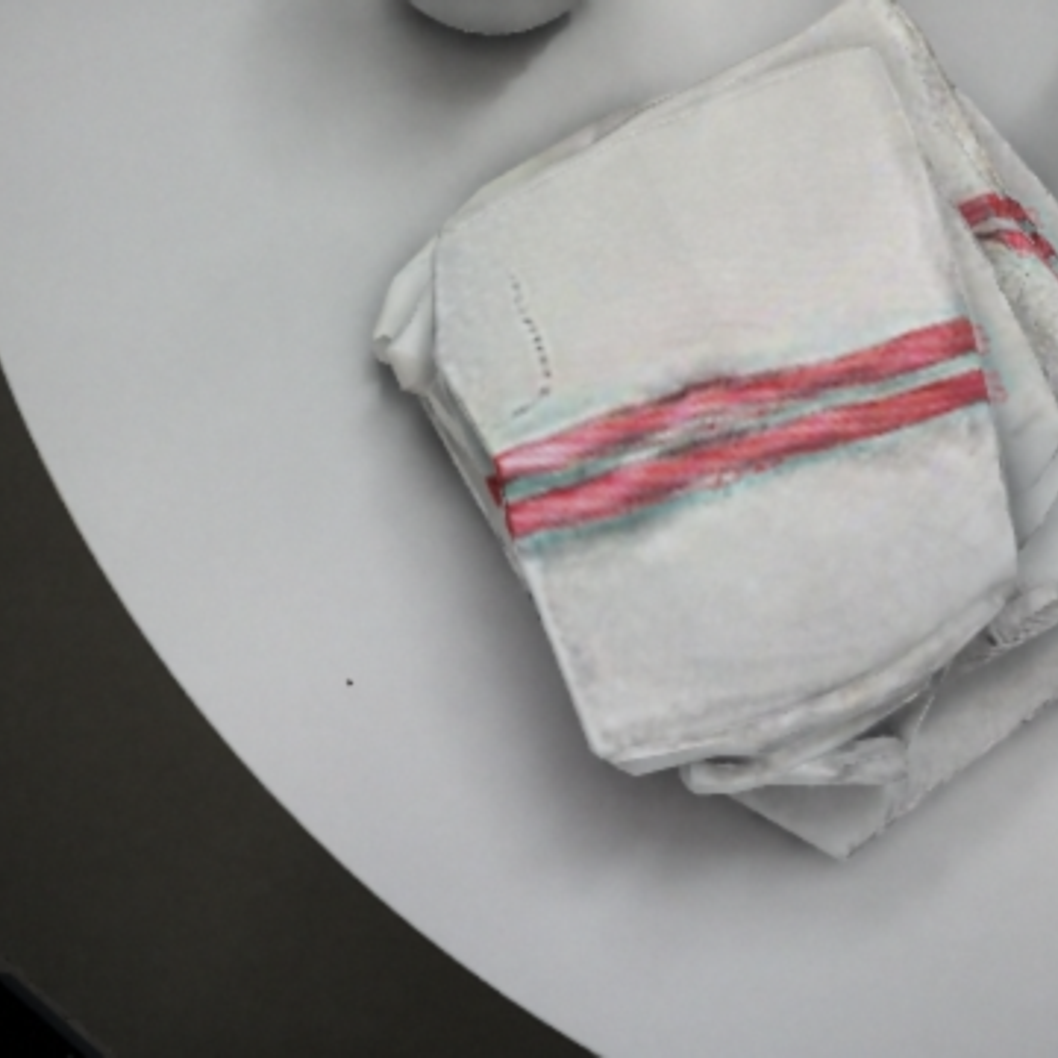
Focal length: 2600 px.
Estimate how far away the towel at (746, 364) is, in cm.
77.4
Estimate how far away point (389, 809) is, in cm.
80.7
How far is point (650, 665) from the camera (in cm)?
75.0
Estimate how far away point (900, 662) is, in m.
0.747
